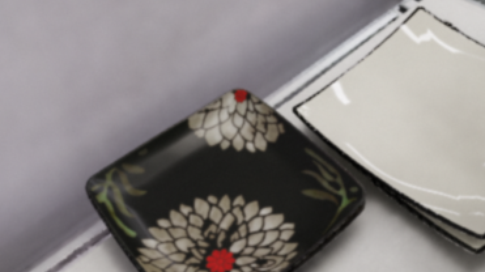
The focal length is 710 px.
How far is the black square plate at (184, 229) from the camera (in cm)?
64.7
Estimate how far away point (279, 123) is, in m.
0.69
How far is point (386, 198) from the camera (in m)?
0.66
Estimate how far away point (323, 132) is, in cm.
67.8
